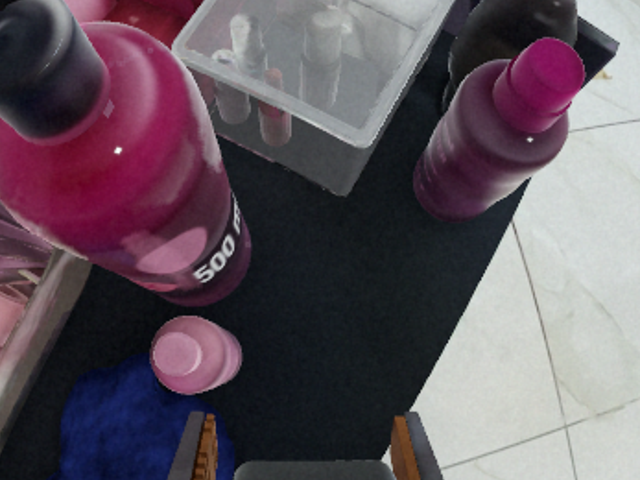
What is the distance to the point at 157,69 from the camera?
14.1cm

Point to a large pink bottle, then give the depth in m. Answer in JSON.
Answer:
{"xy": [118, 215], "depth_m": 0.140}

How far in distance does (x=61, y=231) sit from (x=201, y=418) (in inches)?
2.49

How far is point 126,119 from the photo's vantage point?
13.3 cm

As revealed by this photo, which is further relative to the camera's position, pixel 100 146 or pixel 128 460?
pixel 128 460

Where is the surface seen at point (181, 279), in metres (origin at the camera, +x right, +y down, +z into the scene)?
(-0.058, 0.016, 0.236)

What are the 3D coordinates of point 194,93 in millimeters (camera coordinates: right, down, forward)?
(-33, -40, 152)

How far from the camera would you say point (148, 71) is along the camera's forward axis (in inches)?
5.45

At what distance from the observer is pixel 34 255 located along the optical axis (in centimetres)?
28.6

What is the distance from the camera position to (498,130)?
0.754 feet

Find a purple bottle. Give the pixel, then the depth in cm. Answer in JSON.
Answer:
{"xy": [458, 189], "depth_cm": 28.4}

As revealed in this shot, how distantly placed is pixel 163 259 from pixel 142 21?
0.19 metres

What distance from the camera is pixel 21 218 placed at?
0.14 meters

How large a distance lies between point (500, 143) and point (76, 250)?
0.552 ft

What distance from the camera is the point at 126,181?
0.14m

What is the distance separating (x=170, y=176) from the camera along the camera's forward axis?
0.474 feet

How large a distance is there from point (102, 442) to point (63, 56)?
0.24 meters
